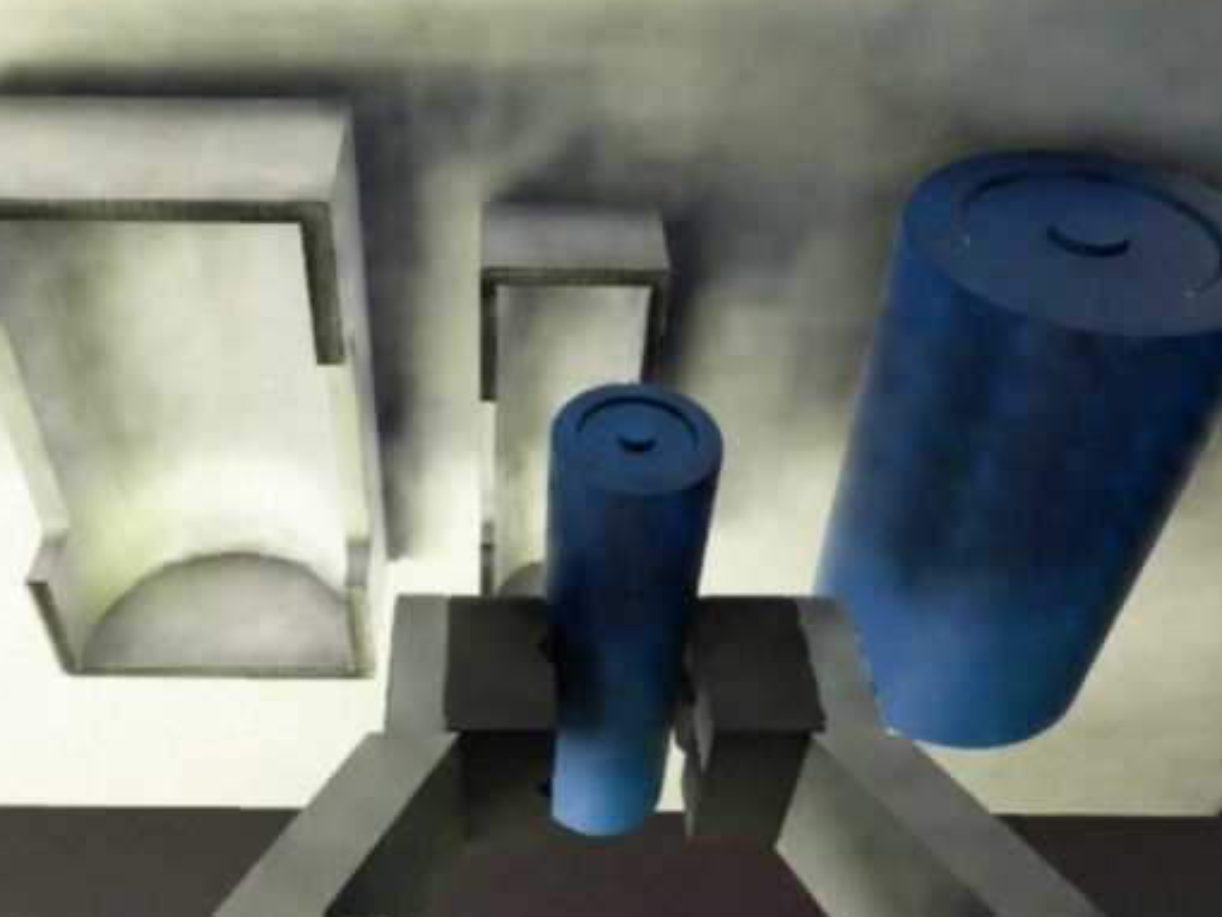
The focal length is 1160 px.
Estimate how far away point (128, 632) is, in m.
0.148
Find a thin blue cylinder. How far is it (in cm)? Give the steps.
Position in the image: (623, 440)
Edge pixels: (547, 604), (693, 615)
Span in pixels = √((693 - 547)² + (615 - 604)²) = 146 px
True span ≈ 1.3 cm
Distance from the camera = focal length · true span / span in pixels = 1160 · 1.3 / 146 = 10.3 cm
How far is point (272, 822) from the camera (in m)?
0.219
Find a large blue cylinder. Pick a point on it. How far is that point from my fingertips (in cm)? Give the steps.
Where the fingertips would meet: at (610, 626), depth ≈ 11.6 cm
Large blue cylinder: at (1059, 414), depth ≈ 10.1 cm
Forward = object depth - fingertip depth = 10.1 - 11.6 = -1.5 cm
Right of the fingertips ≈ 3.7 cm
Down from the fingertips ≈ -2.0 cm
Total distance = √(forward² + right² + down²) = √((-1.5)² + 3.7² + (-2.0)²) = 4.5 cm
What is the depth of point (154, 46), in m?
0.111
